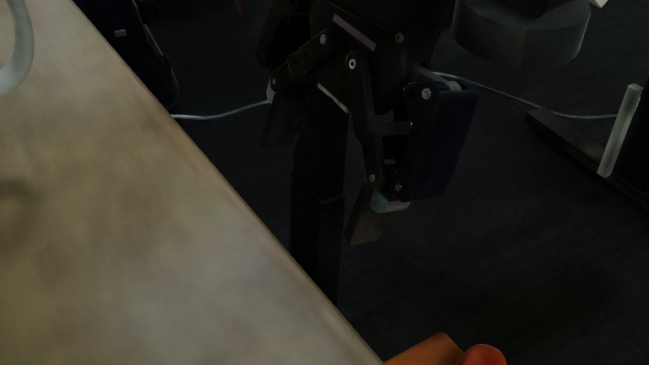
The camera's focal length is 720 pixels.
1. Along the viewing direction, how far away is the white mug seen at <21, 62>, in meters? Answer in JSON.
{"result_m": 0.33}
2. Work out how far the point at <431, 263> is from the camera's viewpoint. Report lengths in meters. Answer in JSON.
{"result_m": 1.40}
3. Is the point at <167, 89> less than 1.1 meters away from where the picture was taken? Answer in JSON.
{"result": false}
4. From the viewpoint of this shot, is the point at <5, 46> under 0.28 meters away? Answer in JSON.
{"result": false}
